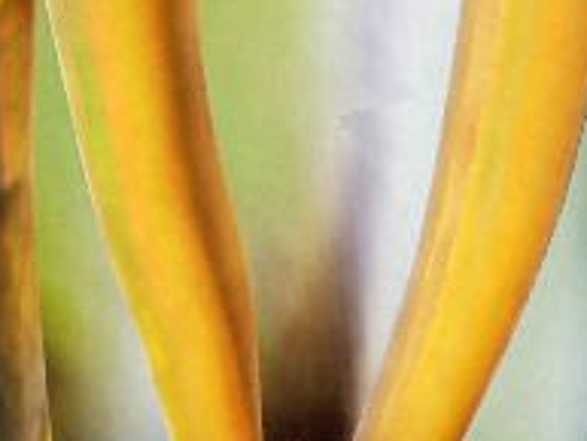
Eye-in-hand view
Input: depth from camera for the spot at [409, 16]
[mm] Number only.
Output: 120
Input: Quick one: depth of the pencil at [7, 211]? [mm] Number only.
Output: 119
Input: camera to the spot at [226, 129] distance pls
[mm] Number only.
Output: 124
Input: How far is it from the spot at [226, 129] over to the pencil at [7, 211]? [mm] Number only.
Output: 28
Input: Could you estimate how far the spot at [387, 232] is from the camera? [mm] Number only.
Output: 131
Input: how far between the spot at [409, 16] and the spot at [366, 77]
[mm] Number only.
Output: 8
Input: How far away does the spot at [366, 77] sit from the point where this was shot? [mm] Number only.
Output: 123
